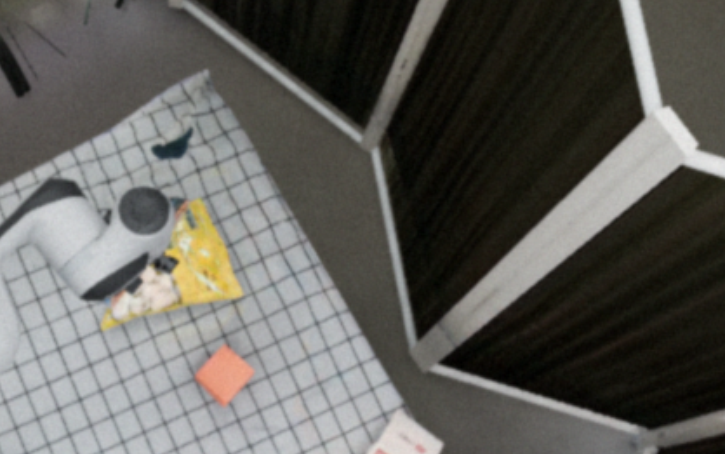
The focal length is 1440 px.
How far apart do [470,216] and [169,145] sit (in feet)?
1.804

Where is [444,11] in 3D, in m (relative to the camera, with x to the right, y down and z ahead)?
(0.134, -0.354, 2.360)

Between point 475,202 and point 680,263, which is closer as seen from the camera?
point 680,263

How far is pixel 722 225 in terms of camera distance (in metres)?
1.636

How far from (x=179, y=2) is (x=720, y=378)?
4.946 ft

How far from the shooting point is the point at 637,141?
151.9 centimetres

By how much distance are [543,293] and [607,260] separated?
28.3 centimetres

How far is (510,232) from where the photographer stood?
6.994 ft

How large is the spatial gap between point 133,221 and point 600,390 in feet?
3.941

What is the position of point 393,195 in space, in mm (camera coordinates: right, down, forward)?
(66, -67, 3062)

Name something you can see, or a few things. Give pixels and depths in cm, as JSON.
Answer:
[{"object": "red-orange cube", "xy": [230, 366], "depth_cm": 238.2}]

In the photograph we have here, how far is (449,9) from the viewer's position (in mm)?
2318

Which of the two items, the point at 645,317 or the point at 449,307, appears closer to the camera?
the point at 645,317

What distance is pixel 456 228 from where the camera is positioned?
2505mm

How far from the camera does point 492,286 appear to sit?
2291 millimetres

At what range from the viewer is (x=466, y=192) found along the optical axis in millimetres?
2384

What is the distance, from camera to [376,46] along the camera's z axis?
2.690 meters

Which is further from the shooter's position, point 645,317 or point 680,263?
point 645,317
